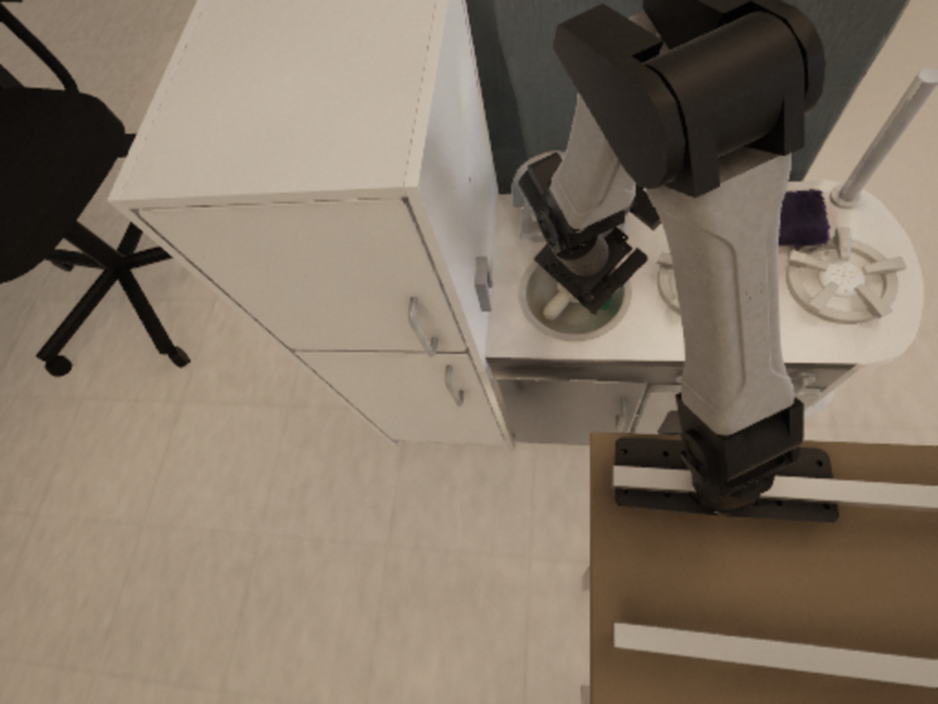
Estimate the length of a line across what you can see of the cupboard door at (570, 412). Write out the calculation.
Actual span ≈ 21.8 cm
Edges: (507, 412), (635, 412)
Apparent span = 635 − 507 = 128 px
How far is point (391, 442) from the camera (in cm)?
123.4
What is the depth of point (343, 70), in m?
0.50
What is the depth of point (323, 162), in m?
0.45
